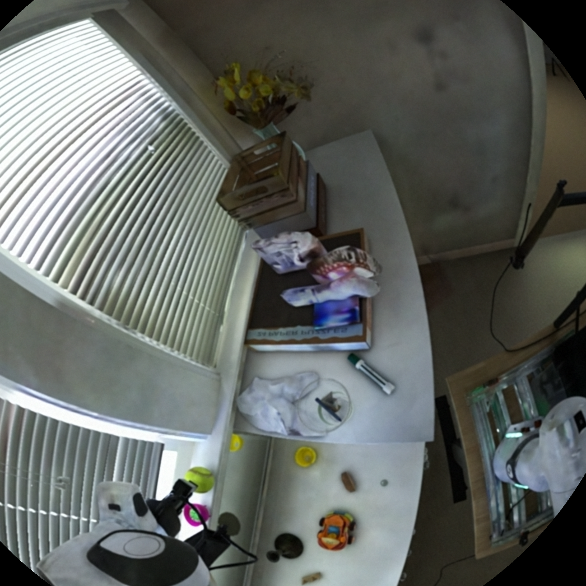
> How far does the spot at (x=237, y=191) lie from the point of view of this shot?
1) 0.584 m
2) 0.823 m
1
> What's the front-to-back distance from the wooden crate at (x=284, y=178) to the vase at (x=266, y=119), relative to the camera?
1) 0.056 m
2) 0.119 m
3) 0.253 m
4) 0.026 m
3
> Give the depth of the orange toy car at (x=339, y=526) relative to the camera.
1) 0.929 m
2) 0.643 m
3) 0.445 m
3
